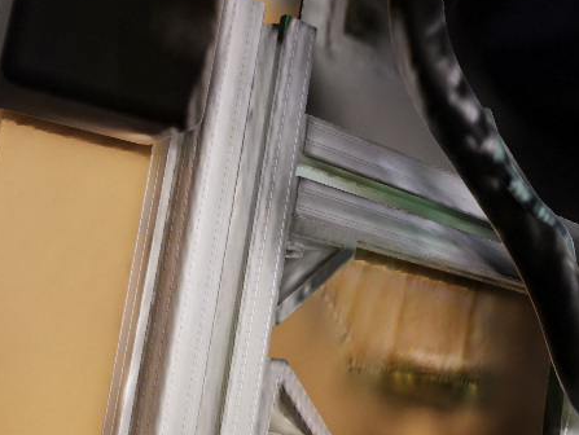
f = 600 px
I'd like the distance from the camera to point <494, 178>. No need to be exact.

21 cm.

What's the depth of point <536, 97> in this frame? No need to be exact.

32 cm.

Which is closer to where the photo was taken from, point <557, 395> or point <79, 69>?

Point <79, 69>.

Work out how far point <398, 57> is from the camera's viewpoint. No need to be exact.

21 cm.

Guess how far point <88, 48> is from the lens. No need to be exact.

17 cm.

distance camera point <78, 114>
No need to be exact.

18 cm.

